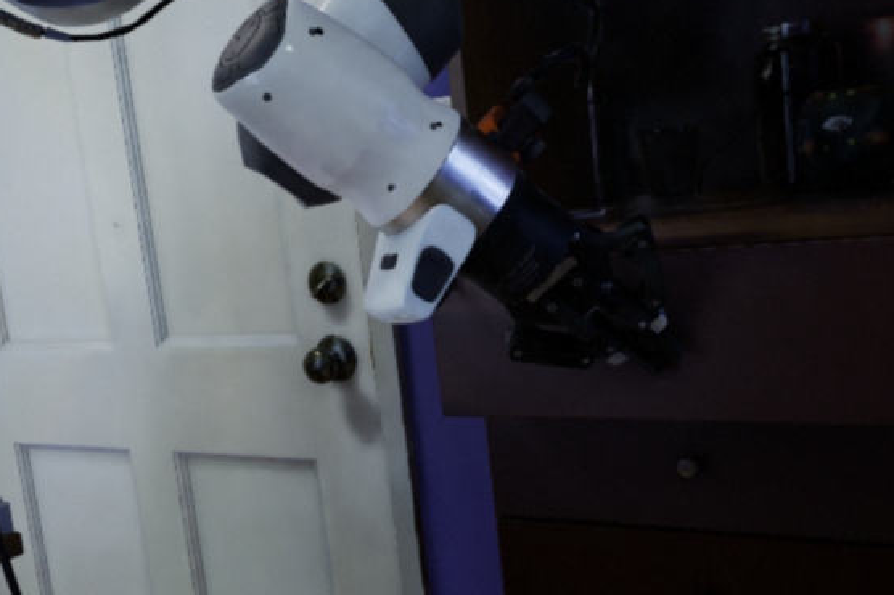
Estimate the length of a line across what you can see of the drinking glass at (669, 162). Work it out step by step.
Physical size ≈ 6.2 cm
Edge pixels: (641, 165), (699, 159)
Size in the image = sqrt((699 - 641)^2 + (165 - 159)^2) = 58 px
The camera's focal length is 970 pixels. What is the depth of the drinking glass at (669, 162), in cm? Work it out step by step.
Depth = focal length * physical size / size in the image = 970 * 6.2 / 58 = 103.7 cm
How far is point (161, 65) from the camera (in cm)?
150.6
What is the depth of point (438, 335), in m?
0.774
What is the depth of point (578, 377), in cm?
72.6
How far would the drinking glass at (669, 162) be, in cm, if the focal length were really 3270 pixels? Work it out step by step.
Depth = focal length * physical size / size in the image = 3270 * 6.2 / 58 = 349.6 cm
